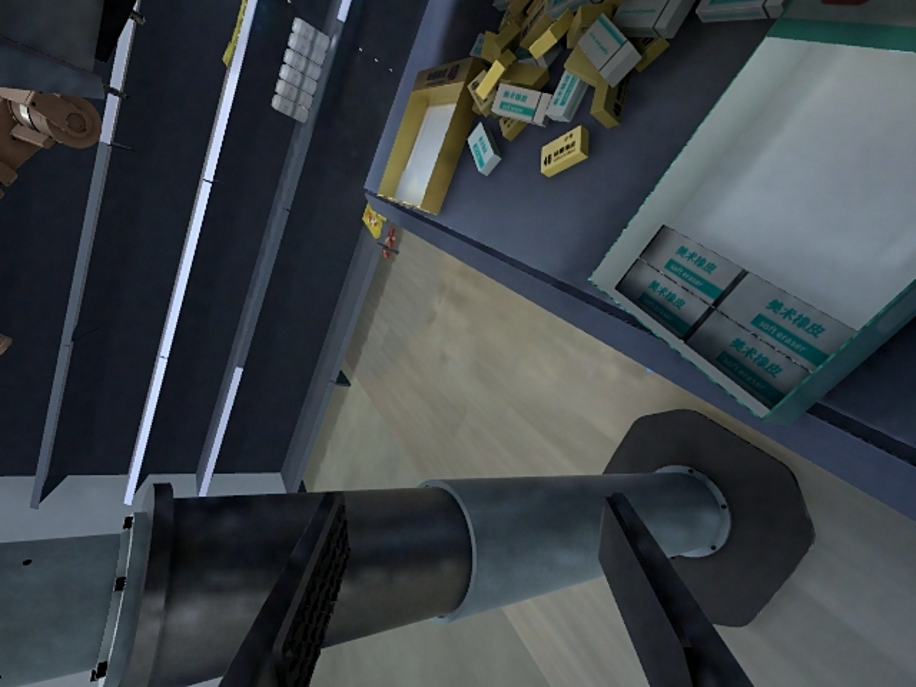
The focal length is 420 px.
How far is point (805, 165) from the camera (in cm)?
19.9
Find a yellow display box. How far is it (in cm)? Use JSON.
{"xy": [432, 161], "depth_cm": 48.9}
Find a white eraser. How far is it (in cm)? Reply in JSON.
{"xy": [610, 63], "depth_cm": 26.5}
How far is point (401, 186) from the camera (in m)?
0.543
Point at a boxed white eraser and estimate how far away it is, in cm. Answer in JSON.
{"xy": [709, 286], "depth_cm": 21.2}
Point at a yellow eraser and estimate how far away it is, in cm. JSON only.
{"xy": [505, 63], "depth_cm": 35.2}
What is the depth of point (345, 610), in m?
0.410
